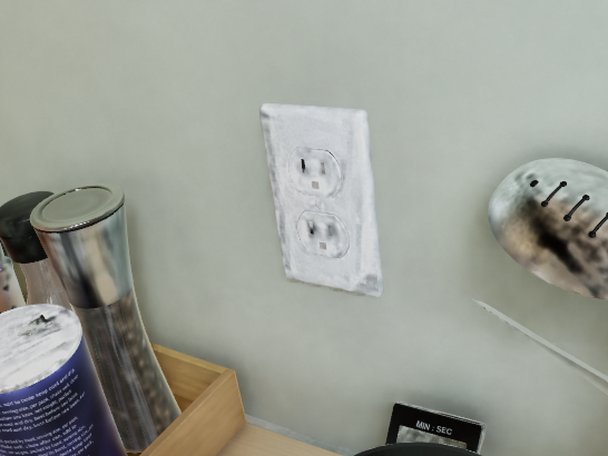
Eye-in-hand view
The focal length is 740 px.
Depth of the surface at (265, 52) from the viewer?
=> Maybe 40.3 cm.
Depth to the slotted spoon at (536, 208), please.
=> Somewhere near 30.1 cm.
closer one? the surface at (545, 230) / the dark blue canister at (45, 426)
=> The surface at (545, 230), it seems.
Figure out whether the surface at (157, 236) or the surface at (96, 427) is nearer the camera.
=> That would be the surface at (96, 427).
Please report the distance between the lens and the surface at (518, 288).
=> Roughly 38.2 cm.
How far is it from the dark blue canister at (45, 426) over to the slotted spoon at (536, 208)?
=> About 29.5 cm.
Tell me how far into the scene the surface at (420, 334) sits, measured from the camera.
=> Roughly 43.5 cm from the viewpoint.
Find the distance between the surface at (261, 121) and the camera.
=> The camera is 42.1 cm from the surface at (261, 121).
